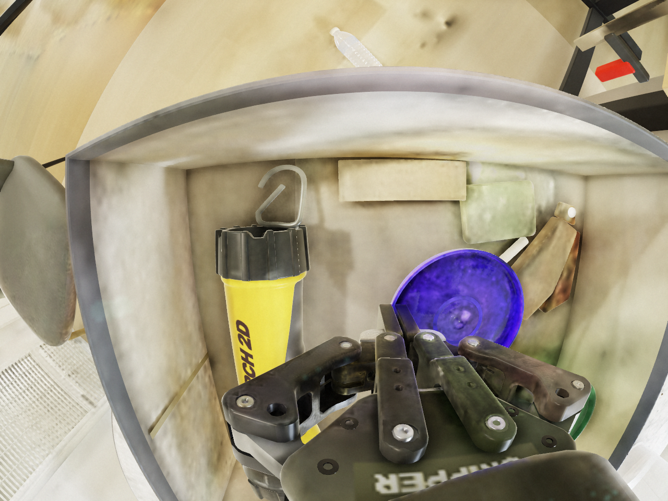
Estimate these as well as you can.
The photo places the light green block at pixel x=480, y=216 at a depth of 18.1cm.
From the camera's viewpoint, the farther of the yellow black torch light at pixel x=269, y=251 and the wooden block at pixel x=407, y=184 is the wooden block.
From the lens, the water bottle at pixel x=361, y=55 is about 74.9cm away.
Of the spot at x=281, y=394 and the spot at x=50, y=195, the one farther from the camera is the spot at x=50, y=195.
The actual distance between the yellow black torch light at pixel x=269, y=251 and the wooden block at pixel x=407, y=184 is close to 8.8cm.
The Euclidean distance from the spot at x=617, y=151 to the light green block at pixel x=480, y=216 measures 9.8cm.
Measured from the camera, the spot at x=123, y=335 is 11.7cm away.
